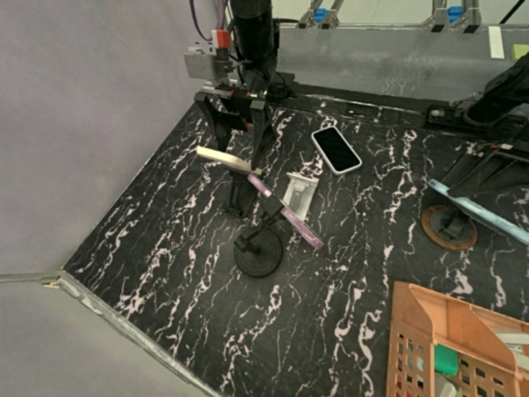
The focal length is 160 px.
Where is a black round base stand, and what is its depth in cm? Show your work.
Pixel: (262, 262)
Endpoints: (249, 227), (283, 252)
Span in pixels = √((283 − 249)² + (252 − 227)²) = 42 px
Real span ≈ 9.5 cm
Distance from the camera = focal length × real span / span in pixels = 160 × 9.5 / 42 = 36.2 cm
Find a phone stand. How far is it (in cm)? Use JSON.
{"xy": [434, 220], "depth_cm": 32.6}
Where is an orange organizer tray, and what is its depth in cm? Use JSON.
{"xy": [463, 327], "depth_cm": 24.5}
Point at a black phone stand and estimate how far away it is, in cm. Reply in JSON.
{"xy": [238, 197], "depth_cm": 36.8}
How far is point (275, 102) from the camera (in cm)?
55.2
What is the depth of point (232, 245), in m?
0.375
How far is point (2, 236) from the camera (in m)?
0.334
